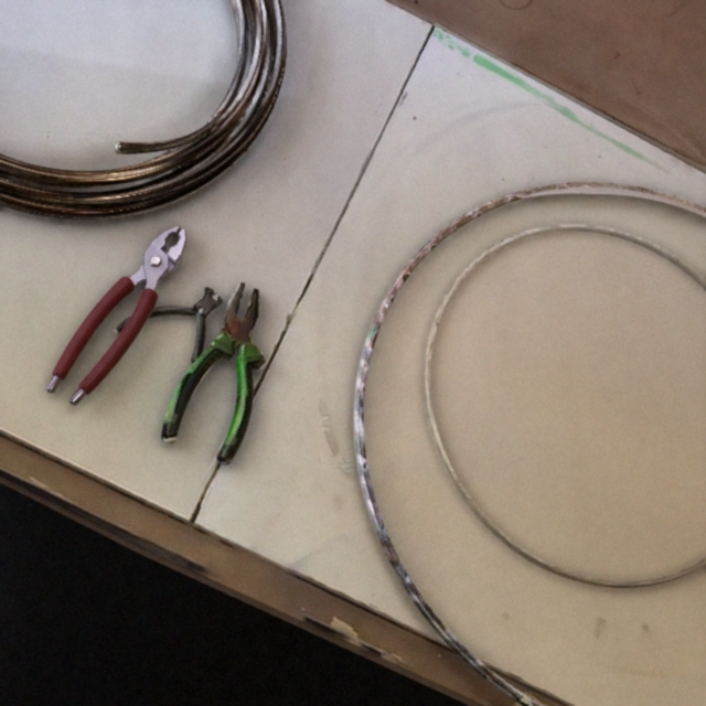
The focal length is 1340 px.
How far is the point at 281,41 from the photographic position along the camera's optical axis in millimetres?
1212

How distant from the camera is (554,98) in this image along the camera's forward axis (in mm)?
1310

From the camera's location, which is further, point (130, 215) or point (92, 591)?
point (92, 591)

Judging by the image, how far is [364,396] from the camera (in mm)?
1135

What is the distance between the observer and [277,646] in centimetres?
163.8

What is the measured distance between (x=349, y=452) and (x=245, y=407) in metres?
0.098

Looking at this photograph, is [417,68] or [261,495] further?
[417,68]

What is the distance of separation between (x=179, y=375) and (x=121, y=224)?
0.473ft

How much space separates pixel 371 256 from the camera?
1200mm

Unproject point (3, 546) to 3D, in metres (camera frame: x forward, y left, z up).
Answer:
(1.597, 0.417, -0.231)

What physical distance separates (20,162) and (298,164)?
0.249 m

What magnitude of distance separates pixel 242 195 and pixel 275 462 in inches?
9.67

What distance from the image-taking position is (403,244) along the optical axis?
1213 millimetres

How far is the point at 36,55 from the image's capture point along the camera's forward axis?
1184mm

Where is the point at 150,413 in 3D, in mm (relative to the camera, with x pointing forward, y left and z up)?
(1100, 167, -49)

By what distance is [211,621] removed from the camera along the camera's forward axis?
5.343ft

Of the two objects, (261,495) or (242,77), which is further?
(242,77)

